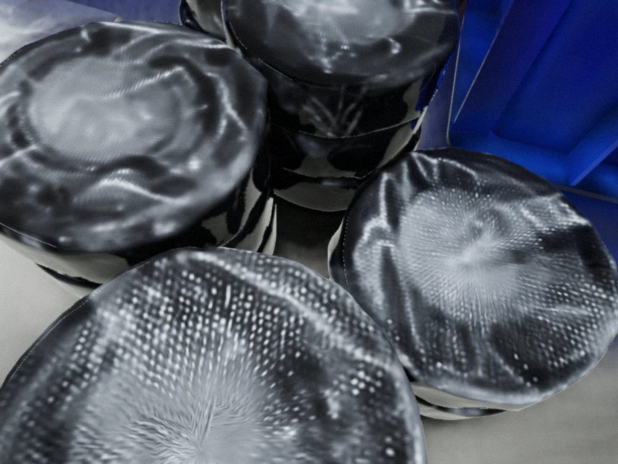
Operator: Verify: the surface at x=76, y=408 has smaller depth from the camera than the surface at x=511, y=8. True or false?
Robot: true
Operator: Verify: the surface at x=195, y=373 has smaller depth from the camera than the surface at x=483, y=264. True or false?
Robot: true
Operator: Verify: the surface at x=99, y=255 has smaller depth from the camera than the surface at x=557, y=153. True or false?
Robot: true
Operator: If you stretched a string from the surface at x=76, y=408 straight to the surface at x=483, y=264, how long would it be?
Robot: 9.8 centimetres
Operator: How far off is the surface at x=279, y=101 from whoever took this picture?
Robot: 11.4 centimetres
Operator: Using depth, how far is the surface at x=511, y=8 from the surface at x=279, y=101?
Robot: 7.5 centimetres
